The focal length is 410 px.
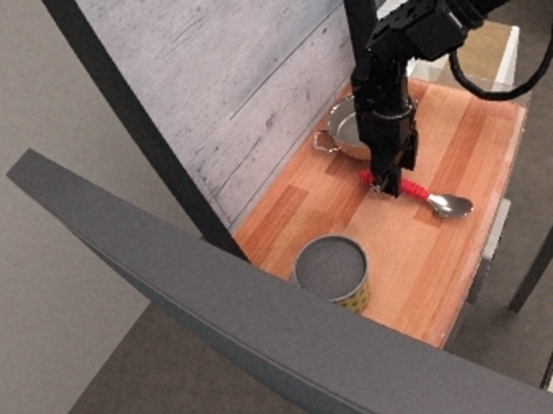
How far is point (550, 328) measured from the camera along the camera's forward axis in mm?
1061

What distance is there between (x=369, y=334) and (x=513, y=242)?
4.427 ft

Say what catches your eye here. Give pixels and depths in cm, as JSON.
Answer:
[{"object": "spoon", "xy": [454, 202], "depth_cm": 43.1}]

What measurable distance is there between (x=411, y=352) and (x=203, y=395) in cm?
126.7

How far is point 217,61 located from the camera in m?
0.375

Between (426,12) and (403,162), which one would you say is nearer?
(426,12)

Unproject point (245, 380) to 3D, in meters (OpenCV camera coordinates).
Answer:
(-0.101, 0.570, 1.258)

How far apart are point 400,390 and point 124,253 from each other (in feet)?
0.600

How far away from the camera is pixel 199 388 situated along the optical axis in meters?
1.277

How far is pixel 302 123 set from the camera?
0.535 meters

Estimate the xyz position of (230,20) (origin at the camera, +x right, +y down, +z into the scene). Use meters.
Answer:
(-0.044, -0.182, 0.369)

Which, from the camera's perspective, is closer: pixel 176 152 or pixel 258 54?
pixel 176 152

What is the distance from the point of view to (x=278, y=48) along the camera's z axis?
1.448ft

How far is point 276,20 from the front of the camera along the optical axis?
1.385ft

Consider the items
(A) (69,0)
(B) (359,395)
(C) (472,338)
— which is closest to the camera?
(B) (359,395)

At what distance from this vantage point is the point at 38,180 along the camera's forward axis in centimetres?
33.3

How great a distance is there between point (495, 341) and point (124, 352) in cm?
130.8

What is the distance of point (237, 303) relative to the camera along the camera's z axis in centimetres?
20.8
